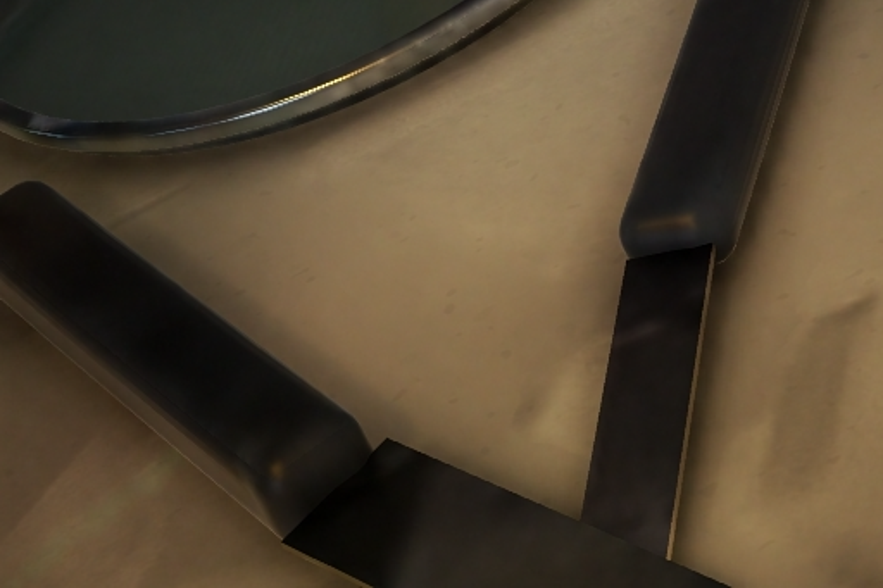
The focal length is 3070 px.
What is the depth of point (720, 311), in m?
0.524
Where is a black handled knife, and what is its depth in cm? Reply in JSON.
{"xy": [654, 338], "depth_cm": 51.3}
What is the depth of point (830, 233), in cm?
53.0
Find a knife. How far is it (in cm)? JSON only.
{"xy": [268, 423], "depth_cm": 50.9}
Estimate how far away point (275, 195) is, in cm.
60.8
